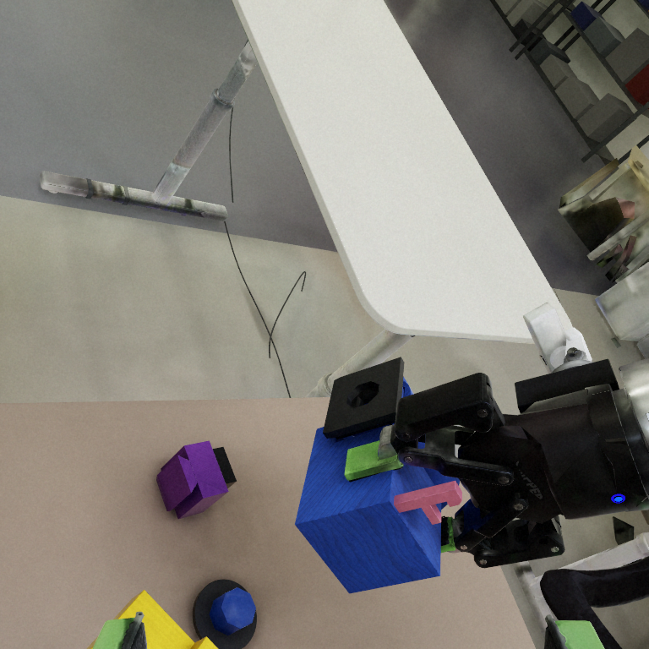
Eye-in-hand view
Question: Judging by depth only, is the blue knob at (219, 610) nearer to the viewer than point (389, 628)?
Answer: Yes.

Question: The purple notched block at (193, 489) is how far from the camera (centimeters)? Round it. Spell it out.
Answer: Sixty centimetres.

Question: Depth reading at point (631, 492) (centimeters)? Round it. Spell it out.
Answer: Thirty-seven centimetres.

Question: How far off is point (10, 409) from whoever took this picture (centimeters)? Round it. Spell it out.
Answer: Sixty centimetres.

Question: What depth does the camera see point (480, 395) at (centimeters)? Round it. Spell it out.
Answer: Thirty-eight centimetres.

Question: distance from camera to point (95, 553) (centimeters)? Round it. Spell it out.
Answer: Fifty-eight centimetres.

